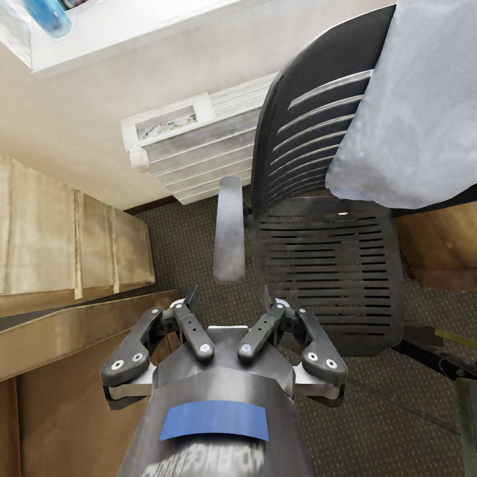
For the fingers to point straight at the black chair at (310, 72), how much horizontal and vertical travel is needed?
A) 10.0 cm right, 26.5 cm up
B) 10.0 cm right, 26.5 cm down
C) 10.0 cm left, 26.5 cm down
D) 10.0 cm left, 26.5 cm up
A
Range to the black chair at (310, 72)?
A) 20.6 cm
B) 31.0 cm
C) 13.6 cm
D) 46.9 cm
A
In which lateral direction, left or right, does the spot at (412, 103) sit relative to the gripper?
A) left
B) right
B
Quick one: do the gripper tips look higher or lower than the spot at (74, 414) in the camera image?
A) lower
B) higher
B
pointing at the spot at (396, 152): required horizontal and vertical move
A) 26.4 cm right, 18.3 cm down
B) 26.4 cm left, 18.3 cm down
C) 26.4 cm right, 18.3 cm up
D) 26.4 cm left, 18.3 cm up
C
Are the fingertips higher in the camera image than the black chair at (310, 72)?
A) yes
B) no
B
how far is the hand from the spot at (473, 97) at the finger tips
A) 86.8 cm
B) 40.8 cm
B
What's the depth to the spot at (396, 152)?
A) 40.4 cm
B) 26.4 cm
B
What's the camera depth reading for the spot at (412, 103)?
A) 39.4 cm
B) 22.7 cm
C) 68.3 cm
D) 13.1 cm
B
